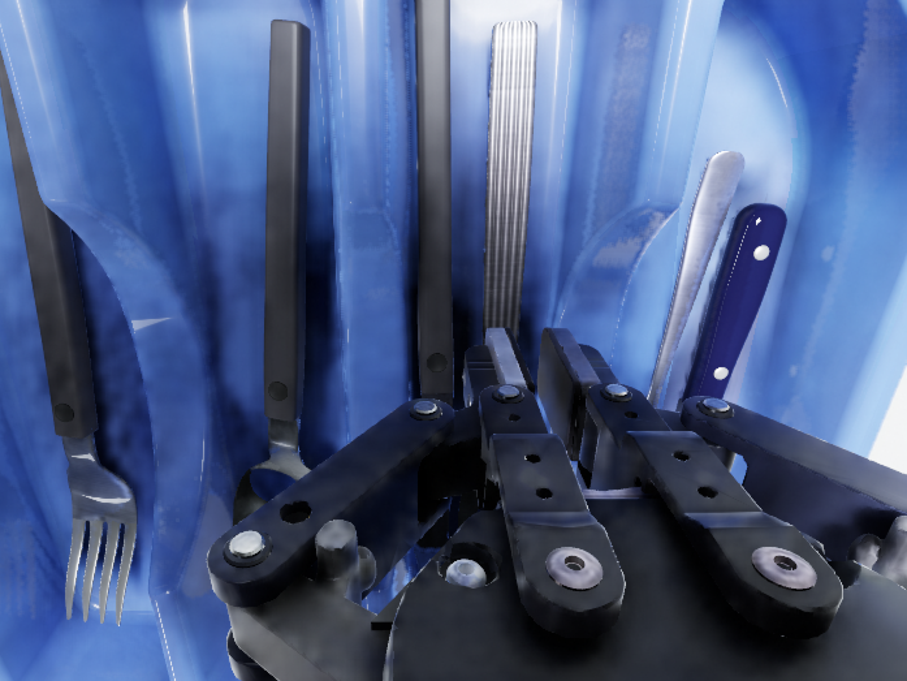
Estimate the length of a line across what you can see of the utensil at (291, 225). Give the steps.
Actual span ≈ 13.7 cm
Opposite edges: (273, 469), (307, 27)
Span in pixels = sqrt((307 - 273)^2 + (469 - 27)^2) = 443 px
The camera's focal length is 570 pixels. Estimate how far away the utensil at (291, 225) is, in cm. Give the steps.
Depth = focal length * actual span / span in pixels = 570 * 13.7 / 443 = 17.6 cm
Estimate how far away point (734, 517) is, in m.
0.081
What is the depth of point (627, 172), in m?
0.133
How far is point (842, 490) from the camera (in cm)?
9.6
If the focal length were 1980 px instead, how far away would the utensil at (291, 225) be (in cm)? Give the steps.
Depth = focal length * actual span / span in pixels = 1980 * 13.7 / 443 = 61.2 cm
